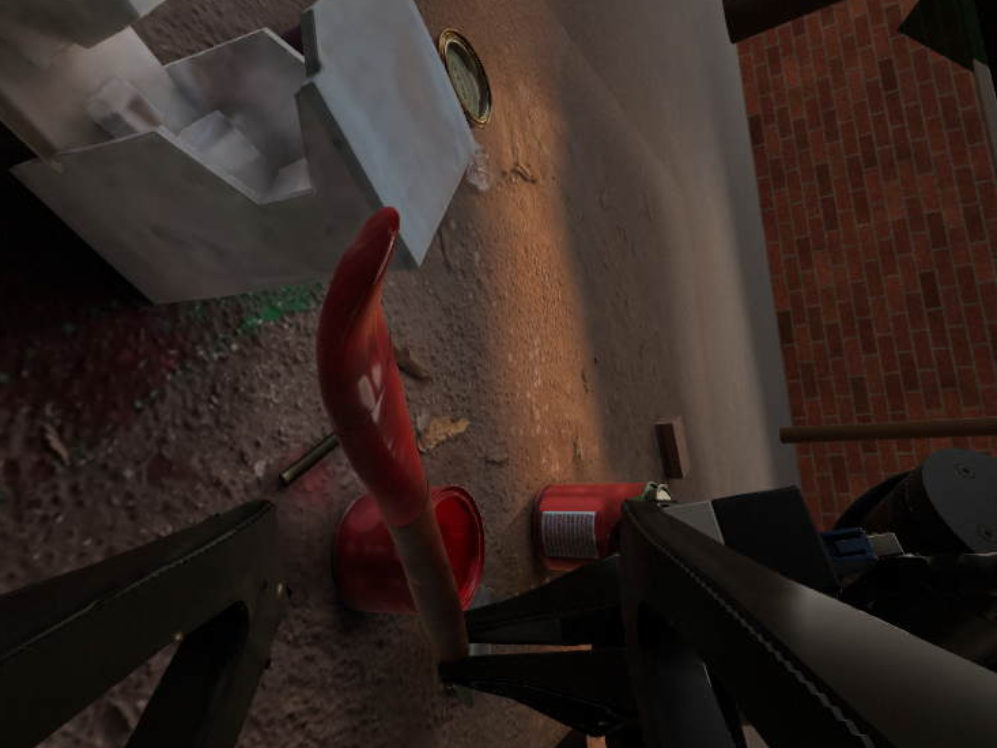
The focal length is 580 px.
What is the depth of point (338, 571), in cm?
37.4
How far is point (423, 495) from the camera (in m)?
0.124
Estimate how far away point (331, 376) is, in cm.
7.6
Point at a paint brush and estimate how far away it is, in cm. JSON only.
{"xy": [369, 366], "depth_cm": 8.5}
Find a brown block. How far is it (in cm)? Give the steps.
Position in the image: (672, 433)
Opposite edges: (667, 416), (678, 478)
Size in pixels = sqrt((678 - 667)^2 + (478 - 416)^2) = 63 px
Actual size: about 11.1 cm
Depth = focal length * actual size / size in pixels = 580 * 11.1 / 63 = 102.2 cm
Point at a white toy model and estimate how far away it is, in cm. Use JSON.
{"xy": [27, 21], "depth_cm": 21.7}
